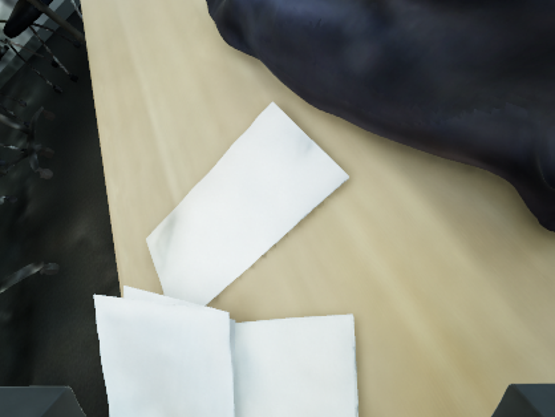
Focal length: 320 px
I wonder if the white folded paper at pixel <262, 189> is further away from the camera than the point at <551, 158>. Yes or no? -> yes
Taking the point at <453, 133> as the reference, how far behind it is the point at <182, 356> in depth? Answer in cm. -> 5.2
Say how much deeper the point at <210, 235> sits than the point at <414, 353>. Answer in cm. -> 11.2
